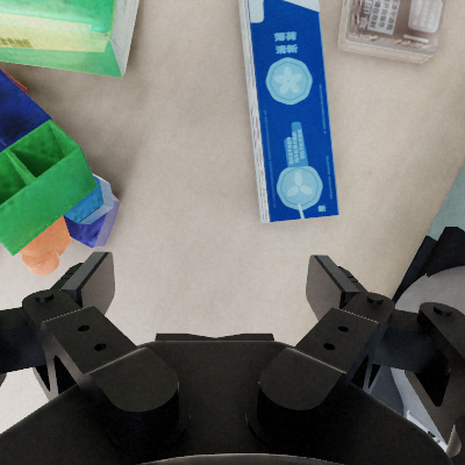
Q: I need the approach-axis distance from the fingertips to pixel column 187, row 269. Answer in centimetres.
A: 13.0 cm
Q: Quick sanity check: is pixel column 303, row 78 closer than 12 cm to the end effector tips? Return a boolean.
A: False
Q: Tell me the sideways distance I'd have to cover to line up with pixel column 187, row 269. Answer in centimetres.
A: Left: 2.1 cm
